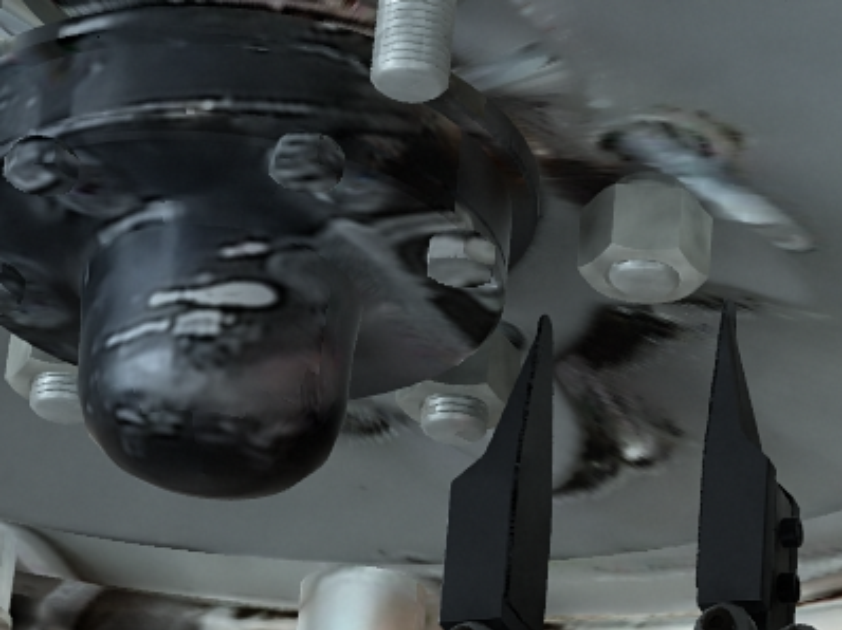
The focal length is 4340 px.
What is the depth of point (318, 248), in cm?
72.3
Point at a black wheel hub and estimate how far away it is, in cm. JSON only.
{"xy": [132, 163], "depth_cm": 70.7}
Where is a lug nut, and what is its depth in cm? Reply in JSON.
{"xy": [682, 239], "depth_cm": 73.3}
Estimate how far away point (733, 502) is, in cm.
70.8
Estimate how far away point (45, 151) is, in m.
0.700
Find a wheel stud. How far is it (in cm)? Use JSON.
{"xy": [424, 36], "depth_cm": 68.1}
